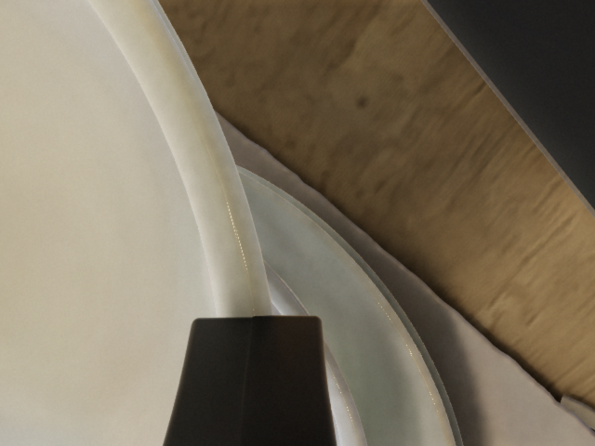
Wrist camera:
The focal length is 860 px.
Can you tell how much farther the camera is from the point at <333, 151> than from the point at <239, 360> in cm? Roughly is fine. Reply in plain English. Answer: From the camera, the point at <333, 151> is more distant than the point at <239, 360> by 14 cm.
Which is closer to where the photo was taken from, the point at <419, 29> or the point at <144, 57>? Reply in plain English. Answer: When the point at <419, 29> and the point at <144, 57> are compared by distance to the camera, the closer is the point at <144, 57>.
Quick one: depth of the point at <232, 58> in cm? Roughly is fine. Reply in plain English. Answer: The distance between the camera and the point at <232, 58> comes out to 22 cm.
distance camera the point at <359, 12>
I need it in cm. Roughly is fine. Reply in plain English. Answer: The camera is separated from the point at <359, 12> by 20 cm.
Find the distance between the point at <415, 240> and the camera. I need it in cm. Roughly is fine. Reply in plain English. Answer: The point at <415, 240> appears at a camera distance of 21 cm.
Can you measure the point at <359, 12> to the point at <415, 240> in cm? Roughly is fine. Reply in plain English. Answer: The Euclidean distance from the point at <359, 12> to the point at <415, 240> measures 6 cm.
